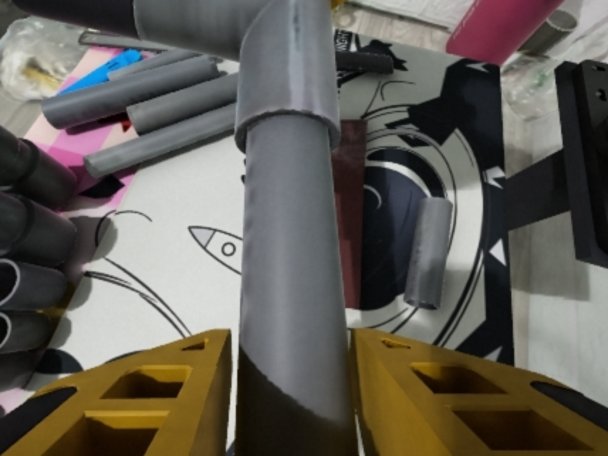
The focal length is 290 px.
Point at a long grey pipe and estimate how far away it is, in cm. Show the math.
Pixel: (299, 293)
Opposite edges: (238, 333), (348, 333)
Span in pixels = 348 - 238 = 110 px
Real span ≈ 2.4 cm
Depth = focal length * real span / span in pixels = 290 * 2.4 / 110 = 6.3 cm
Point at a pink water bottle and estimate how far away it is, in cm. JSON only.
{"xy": [502, 6], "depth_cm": 54.6}
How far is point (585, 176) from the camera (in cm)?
24.9
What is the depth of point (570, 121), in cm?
27.5
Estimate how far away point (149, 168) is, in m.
0.24
